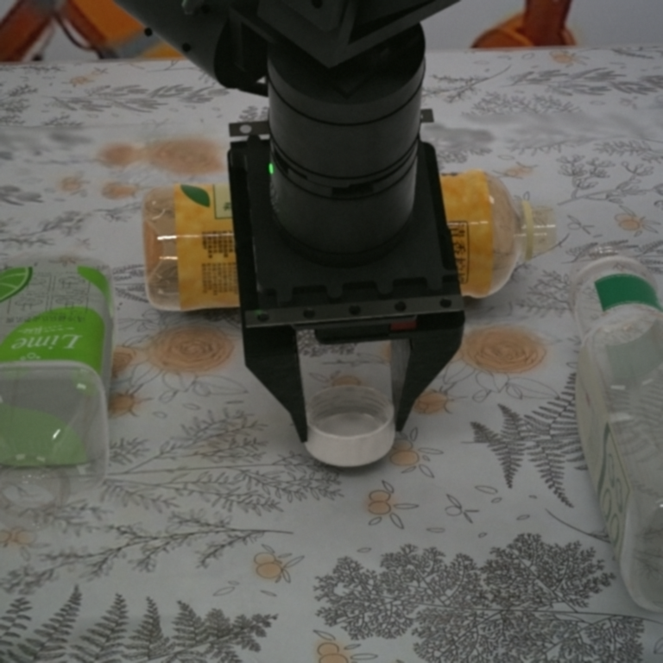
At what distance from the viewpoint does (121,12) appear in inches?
47.09

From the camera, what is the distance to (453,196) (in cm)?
91.2

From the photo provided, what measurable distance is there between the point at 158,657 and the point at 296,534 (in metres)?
0.091

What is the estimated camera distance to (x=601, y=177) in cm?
105.4

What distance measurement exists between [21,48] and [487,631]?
0.608m

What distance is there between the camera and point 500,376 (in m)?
0.892

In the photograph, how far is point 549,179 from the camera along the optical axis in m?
1.051

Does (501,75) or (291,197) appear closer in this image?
(291,197)

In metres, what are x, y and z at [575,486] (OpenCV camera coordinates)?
(0.107, 0.068, 0.822)

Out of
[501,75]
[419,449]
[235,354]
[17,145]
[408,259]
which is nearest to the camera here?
[408,259]

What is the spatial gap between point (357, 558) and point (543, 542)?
0.079 meters

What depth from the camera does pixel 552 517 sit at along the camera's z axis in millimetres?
804

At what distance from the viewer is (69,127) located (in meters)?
1.105

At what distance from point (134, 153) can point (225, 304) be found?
0.190 m

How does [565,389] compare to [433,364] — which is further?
[565,389]

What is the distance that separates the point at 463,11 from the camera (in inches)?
47.69

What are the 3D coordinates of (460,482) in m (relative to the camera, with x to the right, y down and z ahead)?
(0.057, 0.066, 0.825)
